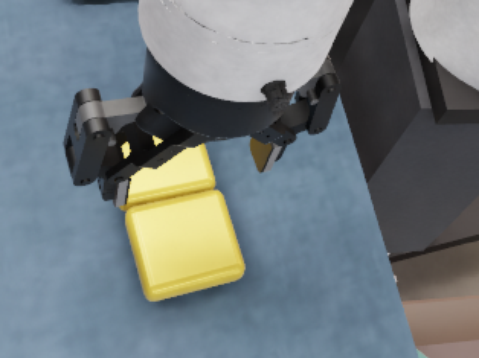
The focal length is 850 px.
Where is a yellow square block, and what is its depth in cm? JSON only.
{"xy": [174, 236], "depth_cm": 56.4}
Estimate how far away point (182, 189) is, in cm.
58.4
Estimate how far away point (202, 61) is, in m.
0.345
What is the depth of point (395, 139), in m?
0.755
